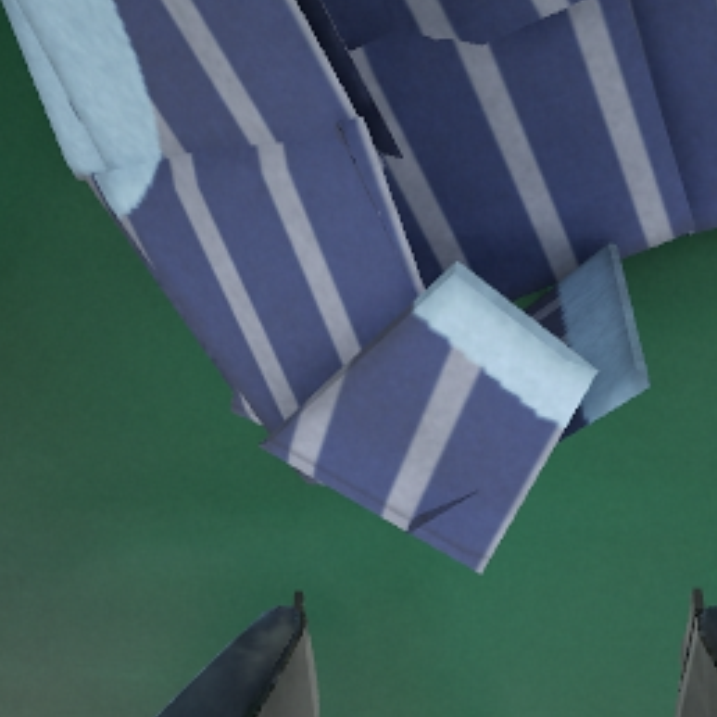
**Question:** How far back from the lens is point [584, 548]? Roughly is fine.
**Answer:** I'd estimate 38 centimetres.

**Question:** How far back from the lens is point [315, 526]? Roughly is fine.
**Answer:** I'd estimate 41 centimetres.

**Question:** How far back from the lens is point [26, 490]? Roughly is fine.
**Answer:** I'd estimate 45 centimetres.

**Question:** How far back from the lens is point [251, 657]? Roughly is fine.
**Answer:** I'd estimate 9 centimetres.

